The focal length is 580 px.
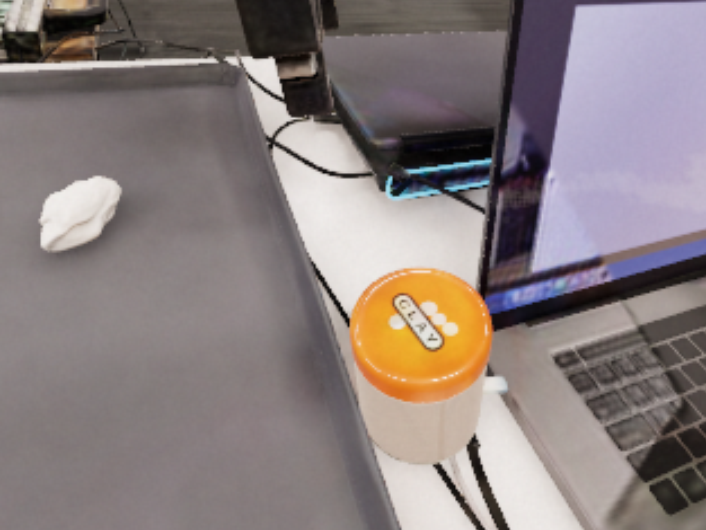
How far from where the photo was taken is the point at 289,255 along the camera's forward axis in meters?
0.44

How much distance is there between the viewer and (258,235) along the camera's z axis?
458 millimetres

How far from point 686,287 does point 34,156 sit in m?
0.54

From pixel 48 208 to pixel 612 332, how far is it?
404mm

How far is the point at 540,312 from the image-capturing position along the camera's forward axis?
0.41 m

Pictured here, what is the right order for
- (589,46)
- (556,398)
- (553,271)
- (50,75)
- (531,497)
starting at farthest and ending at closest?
(50,75)
(553,271)
(556,398)
(531,497)
(589,46)

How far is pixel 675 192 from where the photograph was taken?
1.324 ft

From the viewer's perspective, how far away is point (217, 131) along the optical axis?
554 mm

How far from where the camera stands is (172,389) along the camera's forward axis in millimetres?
361

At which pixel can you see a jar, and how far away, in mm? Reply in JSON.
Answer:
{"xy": [409, 434], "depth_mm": 314}

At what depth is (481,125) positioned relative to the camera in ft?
1.72

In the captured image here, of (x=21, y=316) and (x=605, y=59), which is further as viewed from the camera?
(x=21, y=316)

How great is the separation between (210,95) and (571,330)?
421 millimetres

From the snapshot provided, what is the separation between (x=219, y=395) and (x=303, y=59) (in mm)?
210

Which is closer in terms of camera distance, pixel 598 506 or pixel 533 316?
pixel 598 506

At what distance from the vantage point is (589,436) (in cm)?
35.4

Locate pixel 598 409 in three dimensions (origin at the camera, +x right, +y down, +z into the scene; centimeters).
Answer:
(15.1, 8.4, 36.6)

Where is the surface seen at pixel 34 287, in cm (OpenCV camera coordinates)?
(-20.8, 1.1, 40.4)
